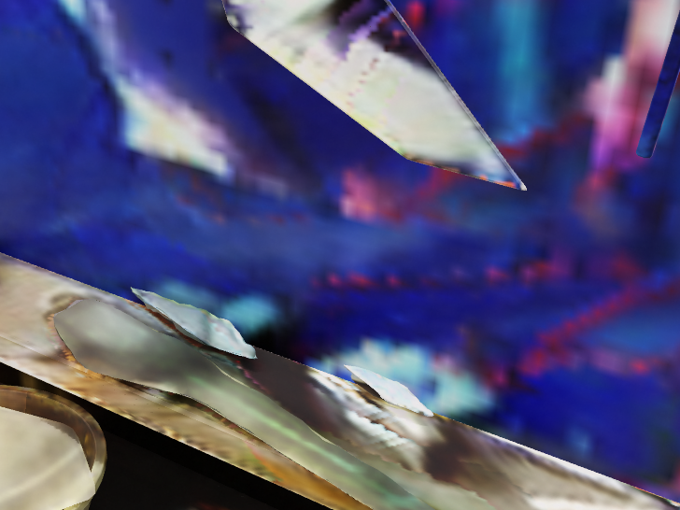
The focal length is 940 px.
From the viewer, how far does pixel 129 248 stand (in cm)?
43.4

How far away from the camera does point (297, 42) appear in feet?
0.979

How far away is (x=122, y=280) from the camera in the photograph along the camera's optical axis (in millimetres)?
443

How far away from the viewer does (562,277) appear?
32.3 cm

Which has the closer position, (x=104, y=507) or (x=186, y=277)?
(x=186, y=277)

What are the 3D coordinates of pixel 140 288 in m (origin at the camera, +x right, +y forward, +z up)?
(-0.093, 0.439, -0.015)

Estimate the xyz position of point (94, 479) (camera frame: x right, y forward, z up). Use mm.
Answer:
(-106, 406, -97)

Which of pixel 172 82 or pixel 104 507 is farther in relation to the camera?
pixel 104 507

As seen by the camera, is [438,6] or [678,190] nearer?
[678,190]

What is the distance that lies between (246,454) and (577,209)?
151 mm

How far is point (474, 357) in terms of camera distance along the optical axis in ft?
1.158

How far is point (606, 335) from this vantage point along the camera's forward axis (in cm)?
32.1

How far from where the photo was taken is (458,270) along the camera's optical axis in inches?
13.54

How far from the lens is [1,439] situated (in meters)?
0.411

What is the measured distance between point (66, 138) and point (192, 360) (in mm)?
124

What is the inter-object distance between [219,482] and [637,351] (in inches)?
9.95

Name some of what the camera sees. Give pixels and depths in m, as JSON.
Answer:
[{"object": "dark blue strip", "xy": [671, 68], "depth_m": 0.240}]

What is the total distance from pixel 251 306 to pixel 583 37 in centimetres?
18.4
